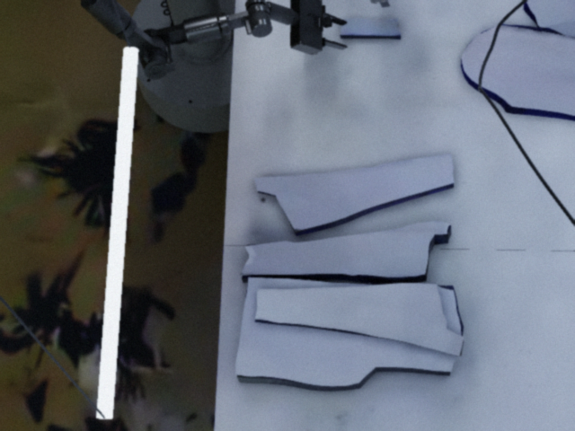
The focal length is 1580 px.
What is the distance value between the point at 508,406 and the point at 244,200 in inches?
37.08

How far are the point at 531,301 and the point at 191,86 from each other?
1.45m

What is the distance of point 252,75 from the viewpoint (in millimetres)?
4654

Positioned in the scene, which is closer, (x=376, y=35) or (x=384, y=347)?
(x=384, y=347)

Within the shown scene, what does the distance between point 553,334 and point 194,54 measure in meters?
1.59

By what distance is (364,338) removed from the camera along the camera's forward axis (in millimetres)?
4312

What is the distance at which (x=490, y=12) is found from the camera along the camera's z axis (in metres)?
4.67

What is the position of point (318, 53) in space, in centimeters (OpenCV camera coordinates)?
(9.1, -47.7, 466.4)

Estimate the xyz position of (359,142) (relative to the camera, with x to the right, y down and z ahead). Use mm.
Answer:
(208, -211, 4568)

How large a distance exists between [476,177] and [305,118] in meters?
0.52

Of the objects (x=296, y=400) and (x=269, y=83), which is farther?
(x=269, y=83)

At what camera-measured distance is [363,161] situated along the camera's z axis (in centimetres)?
454.9

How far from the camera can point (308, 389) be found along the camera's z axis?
4.34 metres

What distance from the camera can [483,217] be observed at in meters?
4.47

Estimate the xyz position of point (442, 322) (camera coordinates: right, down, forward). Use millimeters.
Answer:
(420, 291, 4293)

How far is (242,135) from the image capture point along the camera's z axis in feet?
15.08

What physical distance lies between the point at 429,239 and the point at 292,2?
30.86 inches

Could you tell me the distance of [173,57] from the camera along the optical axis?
5249mm

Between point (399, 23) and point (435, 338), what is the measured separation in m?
0.99

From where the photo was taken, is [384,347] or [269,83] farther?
[269,83]

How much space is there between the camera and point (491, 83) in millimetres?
4572
